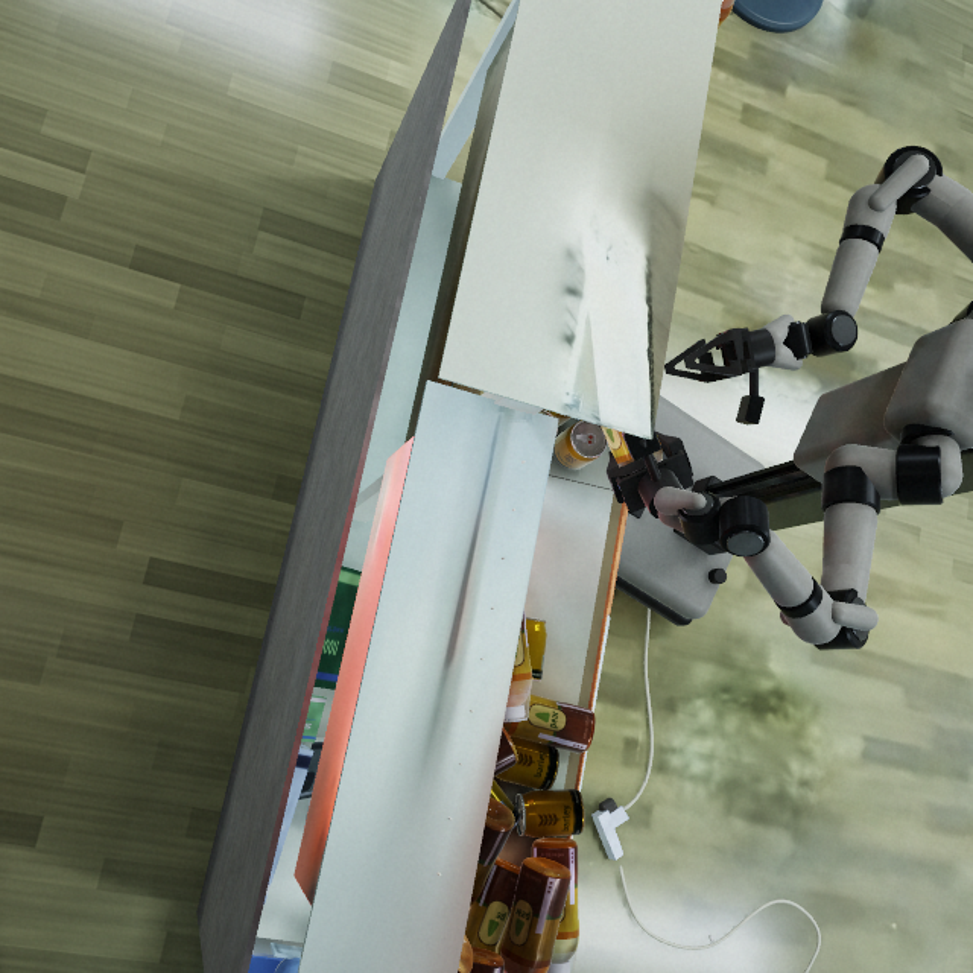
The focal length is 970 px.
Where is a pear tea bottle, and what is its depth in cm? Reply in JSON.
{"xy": [535, 917], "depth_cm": 133.8}
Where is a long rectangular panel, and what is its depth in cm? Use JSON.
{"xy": [654, 239], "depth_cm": 126.9}
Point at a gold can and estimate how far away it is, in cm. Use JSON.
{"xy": [558, 803], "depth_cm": 143.3}
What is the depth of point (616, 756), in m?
2.54
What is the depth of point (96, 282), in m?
2.32
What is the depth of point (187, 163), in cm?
243.3
